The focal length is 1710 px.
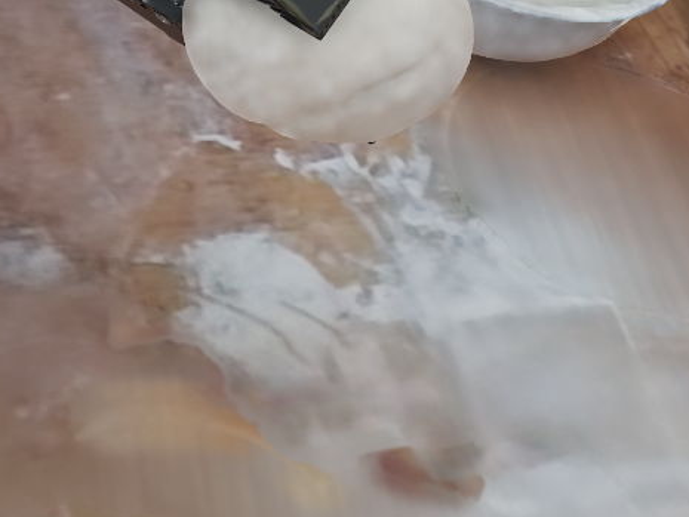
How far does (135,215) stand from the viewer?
595 mm

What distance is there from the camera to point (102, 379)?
539mm

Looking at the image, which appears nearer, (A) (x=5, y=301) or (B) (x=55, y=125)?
(A) (x=5, y=301)

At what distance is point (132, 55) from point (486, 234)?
15.2cm

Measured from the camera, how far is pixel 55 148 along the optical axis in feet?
1.993

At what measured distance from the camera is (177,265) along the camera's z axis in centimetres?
58.3

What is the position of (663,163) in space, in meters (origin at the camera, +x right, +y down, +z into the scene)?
(0.129, -0.038, 0.698)

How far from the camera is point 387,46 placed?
34.6 centimetres

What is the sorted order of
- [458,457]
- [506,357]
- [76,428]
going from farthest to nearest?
[506,357] > [458,457] > [76,428]

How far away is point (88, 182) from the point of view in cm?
60.0

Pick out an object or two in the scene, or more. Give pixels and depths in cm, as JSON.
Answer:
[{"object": "grey bowl", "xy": [506, 18], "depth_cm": 67.1}]

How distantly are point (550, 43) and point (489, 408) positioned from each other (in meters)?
0.178

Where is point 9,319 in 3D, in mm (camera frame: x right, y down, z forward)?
(-108, 20, 546)

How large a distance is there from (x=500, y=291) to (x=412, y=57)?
0.903 feet

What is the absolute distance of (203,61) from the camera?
13.87 inches

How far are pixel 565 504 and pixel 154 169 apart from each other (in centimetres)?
18.8

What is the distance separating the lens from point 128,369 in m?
0.545

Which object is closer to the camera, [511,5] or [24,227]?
[24,227]
